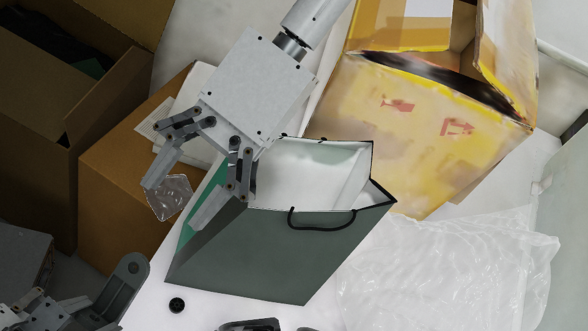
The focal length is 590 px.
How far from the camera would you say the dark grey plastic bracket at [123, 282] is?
approximately 63.3 cm
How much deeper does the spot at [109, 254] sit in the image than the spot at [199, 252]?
approximately 69.6 cm
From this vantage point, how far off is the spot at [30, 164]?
approximately 135.0 cm
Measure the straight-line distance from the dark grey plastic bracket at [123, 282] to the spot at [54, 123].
approximately 74.4 cm
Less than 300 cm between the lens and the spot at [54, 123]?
yes
